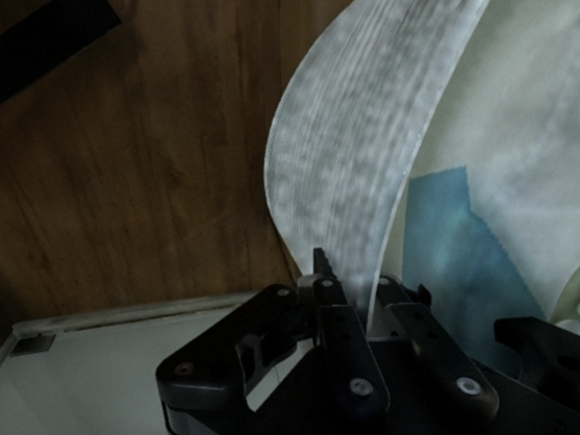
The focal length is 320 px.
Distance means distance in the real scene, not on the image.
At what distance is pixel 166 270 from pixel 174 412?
3.280 feet

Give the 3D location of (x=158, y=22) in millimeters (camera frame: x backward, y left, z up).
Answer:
(-738, 292, 426)

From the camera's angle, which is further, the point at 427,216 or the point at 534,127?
the point at 427,216

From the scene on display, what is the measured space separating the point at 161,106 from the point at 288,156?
660 millimetres

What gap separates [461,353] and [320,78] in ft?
0.716

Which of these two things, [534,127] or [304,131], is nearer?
[534,127]

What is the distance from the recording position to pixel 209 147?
0.872m

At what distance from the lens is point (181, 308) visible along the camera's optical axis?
103.8cm

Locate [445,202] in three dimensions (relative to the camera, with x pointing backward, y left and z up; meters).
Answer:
(-0.113, -0.054, 0.005)

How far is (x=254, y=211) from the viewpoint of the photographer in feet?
3.221

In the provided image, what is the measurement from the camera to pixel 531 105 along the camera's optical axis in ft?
0.291

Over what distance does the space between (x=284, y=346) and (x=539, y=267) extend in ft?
0.293

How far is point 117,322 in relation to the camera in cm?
100.2

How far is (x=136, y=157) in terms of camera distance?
2.755 feet

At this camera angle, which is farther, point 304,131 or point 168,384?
point 304,131

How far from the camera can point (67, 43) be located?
619 millimetres

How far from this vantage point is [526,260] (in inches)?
3.76
